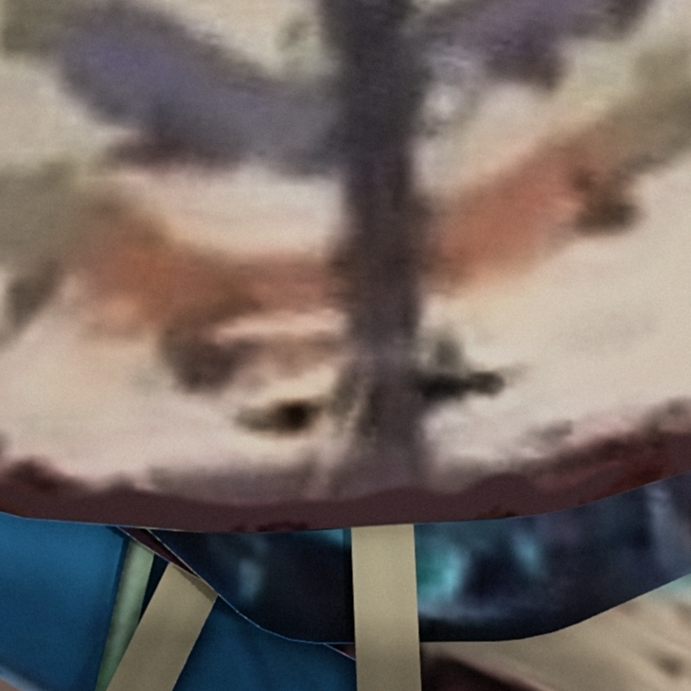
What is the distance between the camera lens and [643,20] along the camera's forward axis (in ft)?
0.33

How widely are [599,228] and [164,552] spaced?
7.6cm

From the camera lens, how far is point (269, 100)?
0.319 ft

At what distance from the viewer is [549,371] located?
93 millimetres

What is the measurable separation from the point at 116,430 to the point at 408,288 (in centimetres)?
4.3

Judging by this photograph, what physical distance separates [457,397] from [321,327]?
0.02 meters

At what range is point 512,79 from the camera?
0.10 m

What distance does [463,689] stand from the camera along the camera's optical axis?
0.10m

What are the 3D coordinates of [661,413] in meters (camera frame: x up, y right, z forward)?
(-0.009, 0.042, 0.093)

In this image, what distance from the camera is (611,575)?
3.74 inches

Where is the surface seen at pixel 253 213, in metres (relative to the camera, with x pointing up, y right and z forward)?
(0.018, -0.013, 0.096)

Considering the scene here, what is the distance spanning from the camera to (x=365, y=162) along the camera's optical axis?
0.316ft

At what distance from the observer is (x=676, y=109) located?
0.320 feet

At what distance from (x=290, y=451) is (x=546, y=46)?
0.07 meters

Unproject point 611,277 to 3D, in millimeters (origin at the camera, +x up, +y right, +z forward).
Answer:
(9, 37, 95)

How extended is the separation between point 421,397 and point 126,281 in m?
0.04

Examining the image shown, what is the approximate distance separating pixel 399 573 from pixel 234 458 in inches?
1.06

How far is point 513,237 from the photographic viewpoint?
9.5cm
